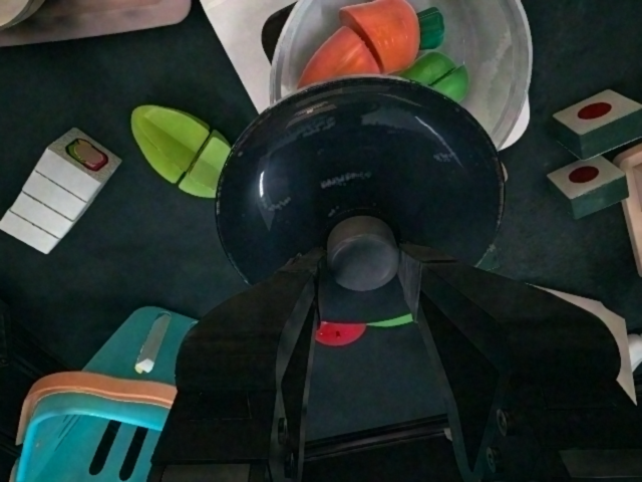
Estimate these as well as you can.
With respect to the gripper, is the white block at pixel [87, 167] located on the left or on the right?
left
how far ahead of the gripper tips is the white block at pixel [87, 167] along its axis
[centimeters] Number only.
12.2
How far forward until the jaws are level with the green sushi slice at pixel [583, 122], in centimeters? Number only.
13.1
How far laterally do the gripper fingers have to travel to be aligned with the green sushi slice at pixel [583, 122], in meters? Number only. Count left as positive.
-0.153
